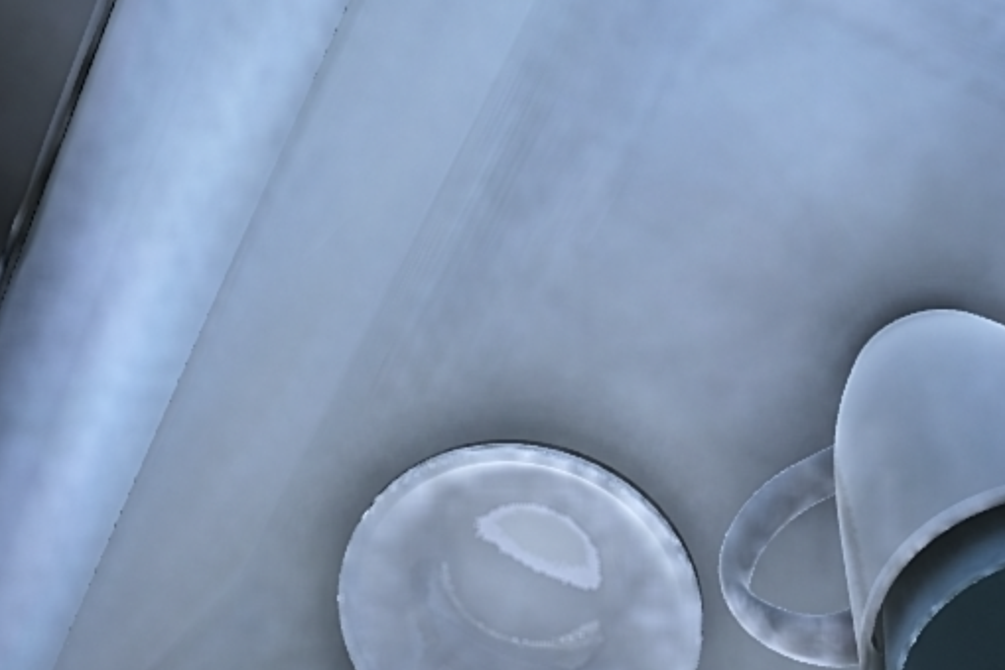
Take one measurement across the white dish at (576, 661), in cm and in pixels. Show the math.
Physical span ≈ 13.7 cm
Edge pixels: (339, 605), (703, 605)
Span in pixels = 703 - 339 = 364 px
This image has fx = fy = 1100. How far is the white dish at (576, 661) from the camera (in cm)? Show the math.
Depth = focal length · physical span / span in pixels = 1100 · 13.7 / 364 = 41.4 cm
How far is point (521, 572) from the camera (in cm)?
44.0
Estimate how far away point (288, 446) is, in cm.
37.2
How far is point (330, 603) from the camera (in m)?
0.458
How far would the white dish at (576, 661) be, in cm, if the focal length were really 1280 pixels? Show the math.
Depth = focal length · physical span / span in pixels = 1280 · 13.7 / 364 = 48.2 cm
